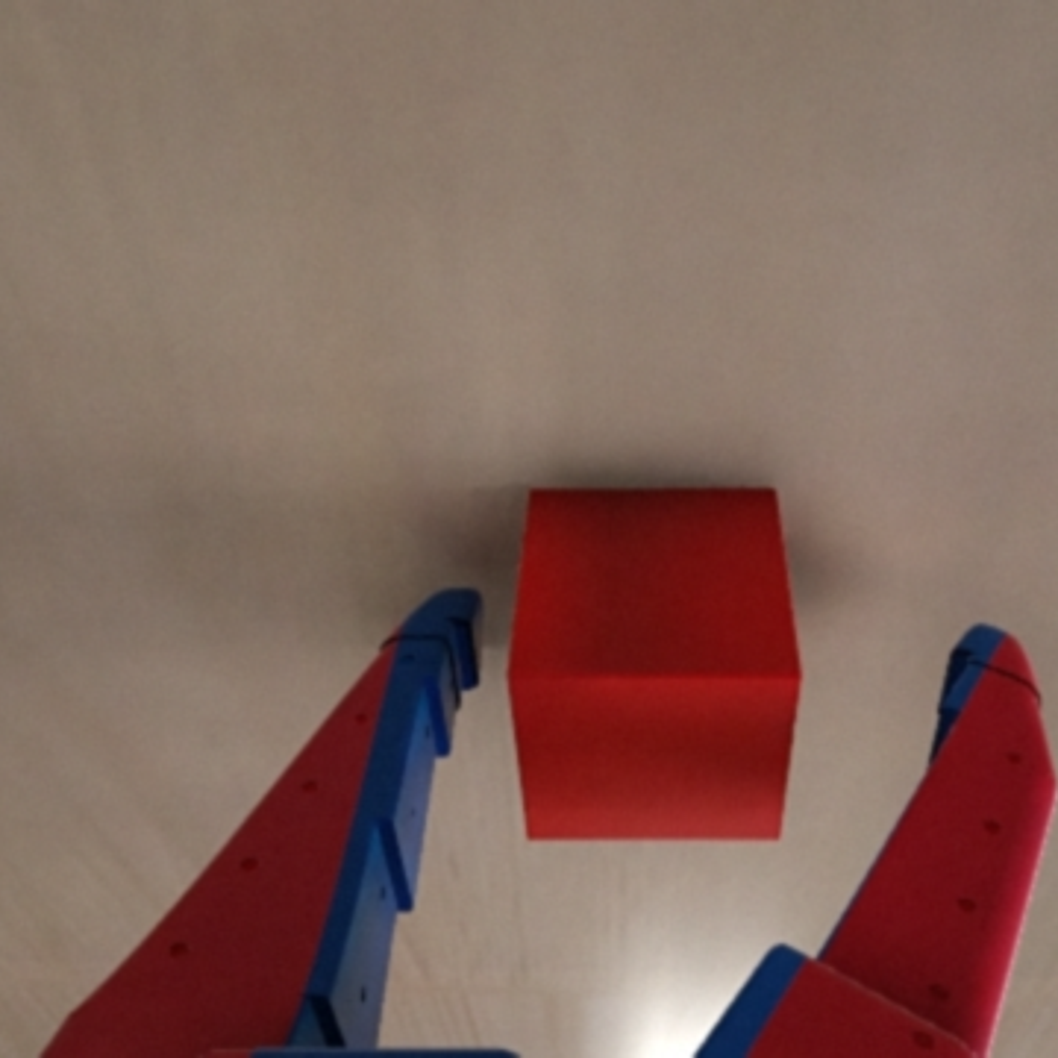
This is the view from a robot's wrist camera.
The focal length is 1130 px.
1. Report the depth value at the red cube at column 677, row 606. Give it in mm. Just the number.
123
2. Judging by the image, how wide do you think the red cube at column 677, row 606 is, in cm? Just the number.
3.0
